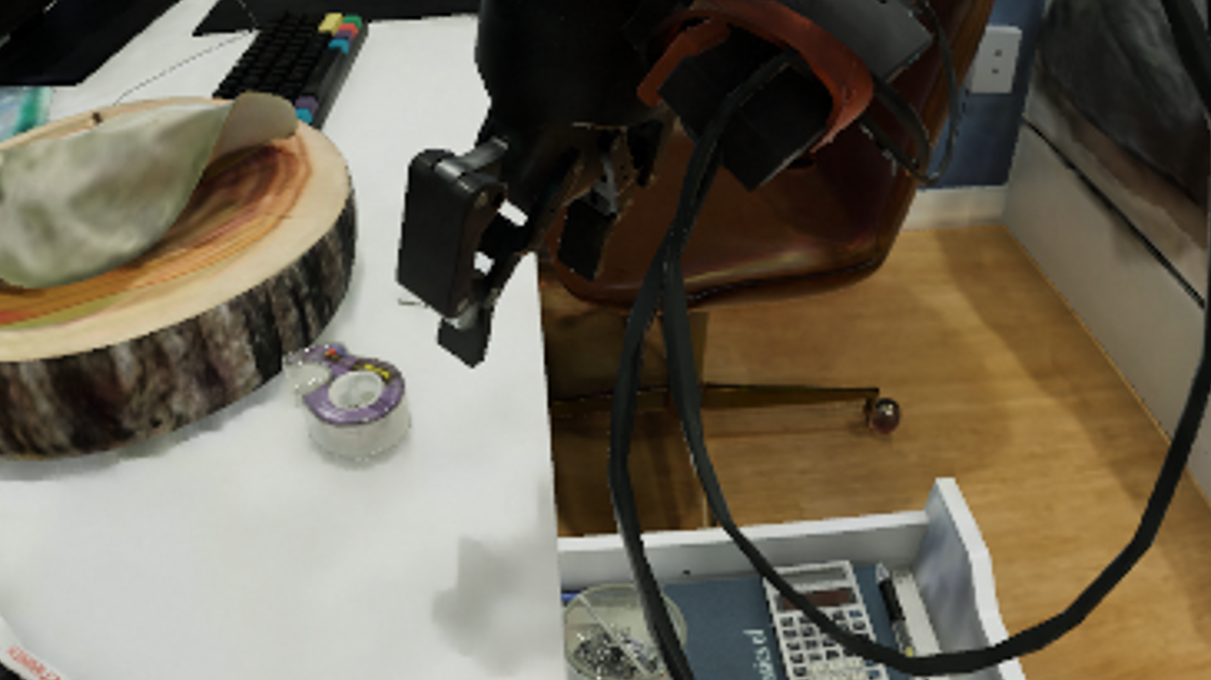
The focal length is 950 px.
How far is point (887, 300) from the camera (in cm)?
178.4
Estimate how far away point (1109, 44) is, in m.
1.425
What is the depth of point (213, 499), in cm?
46.6
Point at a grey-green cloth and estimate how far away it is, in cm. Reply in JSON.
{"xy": [147, 177], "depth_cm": 52.6}
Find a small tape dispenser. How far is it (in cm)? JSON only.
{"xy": [353, 376], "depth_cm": 50.1}
